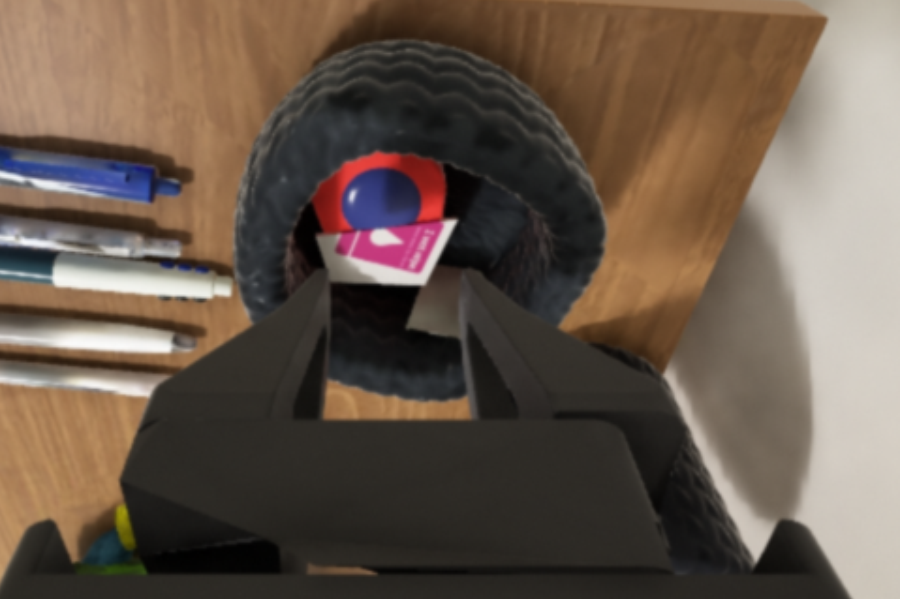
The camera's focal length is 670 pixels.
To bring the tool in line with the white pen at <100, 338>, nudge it left.
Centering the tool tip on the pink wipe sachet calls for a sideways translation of 0.006 m right.
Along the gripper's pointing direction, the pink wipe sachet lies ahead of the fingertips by 0.028 m.
